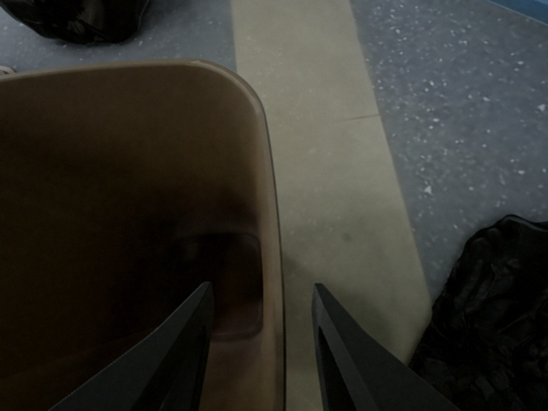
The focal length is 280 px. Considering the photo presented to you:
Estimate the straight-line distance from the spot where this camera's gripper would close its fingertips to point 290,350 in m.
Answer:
0.266

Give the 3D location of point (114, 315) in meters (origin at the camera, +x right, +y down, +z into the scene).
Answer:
(-0.153, 0.105, 0.269)

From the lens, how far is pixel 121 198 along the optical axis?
25.2cm

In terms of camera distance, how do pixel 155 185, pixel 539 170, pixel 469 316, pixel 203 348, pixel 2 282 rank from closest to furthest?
1. pixel 203 348
2. pixel 2 282
3. pixel 155 185
4. pixel 469 316
5. pixel 539 170

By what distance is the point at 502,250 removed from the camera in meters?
0.296

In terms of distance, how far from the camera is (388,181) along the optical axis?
1.255ft

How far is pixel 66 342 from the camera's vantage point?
0.217m

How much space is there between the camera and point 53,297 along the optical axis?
0.213m

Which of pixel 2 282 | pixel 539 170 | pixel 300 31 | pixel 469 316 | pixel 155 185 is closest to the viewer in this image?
pixel 2 282

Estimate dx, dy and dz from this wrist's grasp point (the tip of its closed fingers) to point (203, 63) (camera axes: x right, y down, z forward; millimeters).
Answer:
(-29, -101, 22)

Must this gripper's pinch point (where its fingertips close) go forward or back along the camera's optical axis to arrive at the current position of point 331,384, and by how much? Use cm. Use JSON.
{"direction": "back", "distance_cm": 2.1}

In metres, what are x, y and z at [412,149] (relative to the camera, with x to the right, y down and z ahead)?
(0.195, -0.079, 0.393)

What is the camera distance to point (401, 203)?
0.373 meters

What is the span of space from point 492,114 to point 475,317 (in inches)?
11.16

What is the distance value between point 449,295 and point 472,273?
1.51 inches

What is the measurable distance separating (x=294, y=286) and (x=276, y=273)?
26.6 centimetres

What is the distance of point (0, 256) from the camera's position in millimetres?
182

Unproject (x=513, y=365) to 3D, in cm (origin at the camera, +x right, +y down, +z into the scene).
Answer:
(24.5, 16.4, 28.6)

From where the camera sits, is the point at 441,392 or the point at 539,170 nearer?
the point at 441,392

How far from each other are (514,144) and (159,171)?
45.2cm

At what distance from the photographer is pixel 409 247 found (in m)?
0.356

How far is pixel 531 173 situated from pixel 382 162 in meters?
0.190

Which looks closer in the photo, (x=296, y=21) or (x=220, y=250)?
(x=220, y=250)

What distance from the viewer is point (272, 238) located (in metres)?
0.104

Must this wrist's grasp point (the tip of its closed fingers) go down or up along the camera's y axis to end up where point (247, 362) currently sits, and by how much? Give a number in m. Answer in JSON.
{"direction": "down", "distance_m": 0.101}

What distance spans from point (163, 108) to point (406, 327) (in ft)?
1.122

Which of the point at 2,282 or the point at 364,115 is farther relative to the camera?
the point at 364,115
